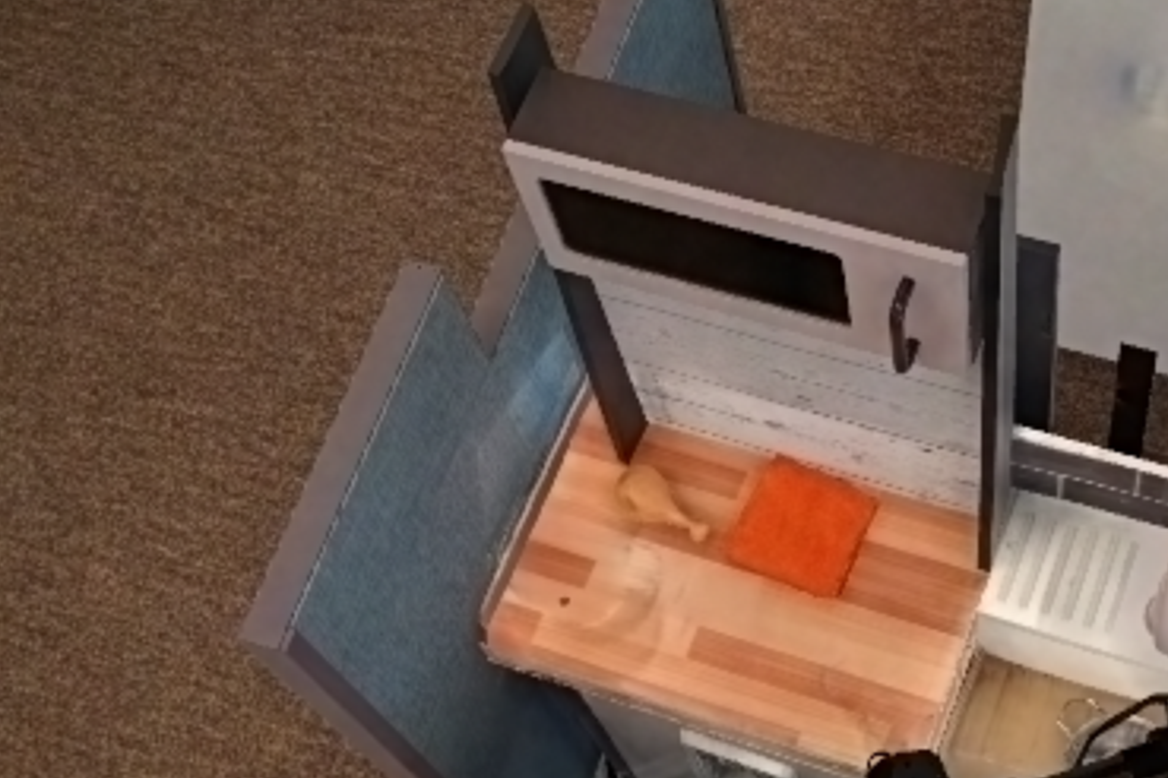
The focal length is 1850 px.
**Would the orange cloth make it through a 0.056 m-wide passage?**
Nope

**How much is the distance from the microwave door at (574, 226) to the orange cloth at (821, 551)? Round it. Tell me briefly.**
approx 0.4 m

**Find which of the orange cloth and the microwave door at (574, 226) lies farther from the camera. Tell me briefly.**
The orange cloth is the farther one.

